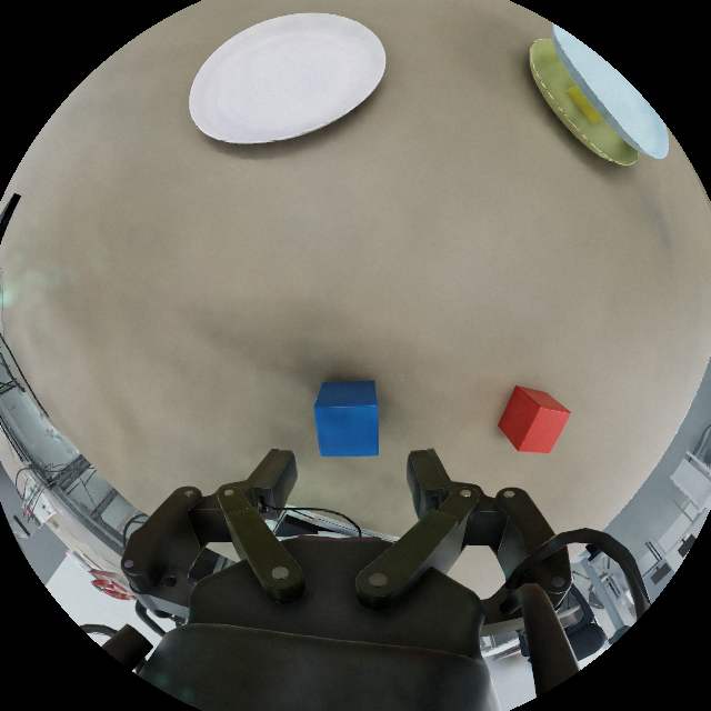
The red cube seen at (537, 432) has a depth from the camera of 20.1 cm.
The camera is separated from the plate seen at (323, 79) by 14.9 cm.
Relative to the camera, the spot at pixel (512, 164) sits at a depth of 17.3 cm.
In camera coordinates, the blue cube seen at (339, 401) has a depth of 20.2 cm.
